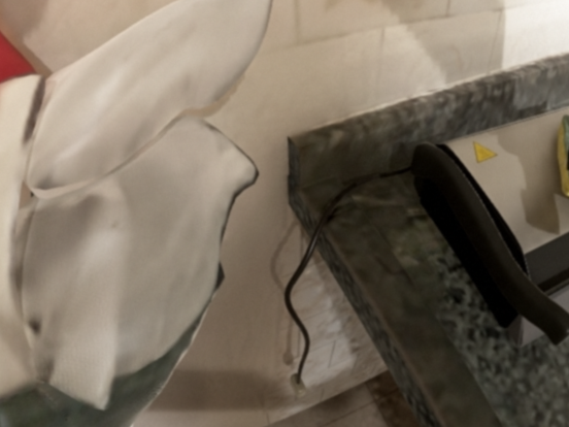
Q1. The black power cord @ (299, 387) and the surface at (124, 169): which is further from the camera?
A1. black power cord @ (299, 387)

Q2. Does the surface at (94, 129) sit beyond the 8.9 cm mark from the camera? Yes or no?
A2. yes

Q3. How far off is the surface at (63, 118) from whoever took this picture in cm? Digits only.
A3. 17.0

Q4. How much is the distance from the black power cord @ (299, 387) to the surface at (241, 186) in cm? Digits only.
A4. 51.7

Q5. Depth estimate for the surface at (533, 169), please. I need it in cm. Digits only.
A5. 34.9

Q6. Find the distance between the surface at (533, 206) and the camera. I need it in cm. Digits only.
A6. 32.6

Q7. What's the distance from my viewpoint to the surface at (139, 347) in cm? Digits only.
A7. 19.4

